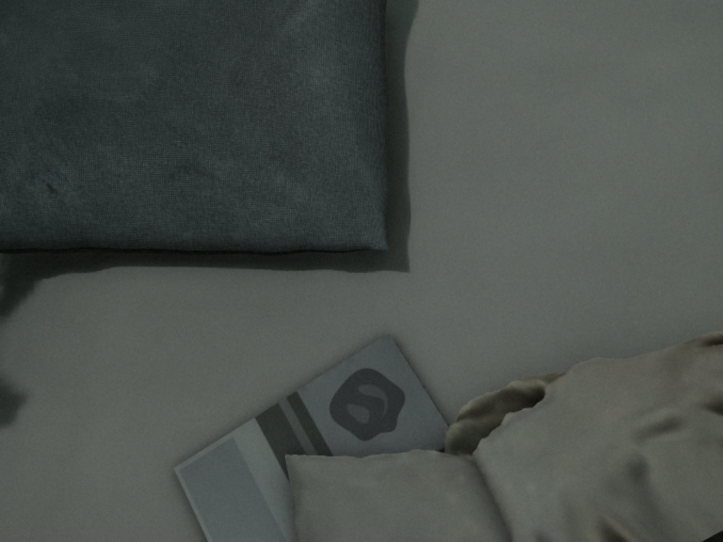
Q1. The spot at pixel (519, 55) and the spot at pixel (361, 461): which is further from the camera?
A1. the spot at pixel (519, 55)

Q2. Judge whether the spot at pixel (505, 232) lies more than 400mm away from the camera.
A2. yep

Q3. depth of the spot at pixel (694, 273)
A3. roughly 823mm

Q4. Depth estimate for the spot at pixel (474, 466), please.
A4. roughly 718mm

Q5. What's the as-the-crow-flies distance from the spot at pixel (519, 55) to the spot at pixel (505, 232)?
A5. roughly 181mm

